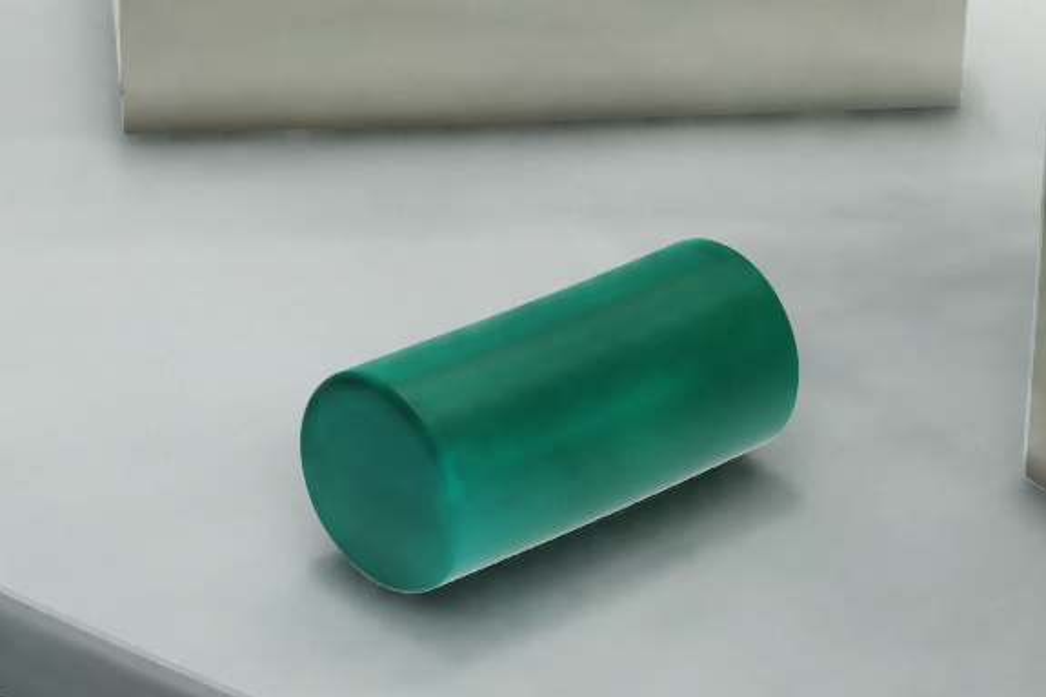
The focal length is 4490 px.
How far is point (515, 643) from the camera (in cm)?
56.0
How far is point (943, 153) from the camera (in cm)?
69.0
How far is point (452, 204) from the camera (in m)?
0.673
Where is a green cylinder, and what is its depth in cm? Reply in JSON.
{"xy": [644, 368], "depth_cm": 57.4}
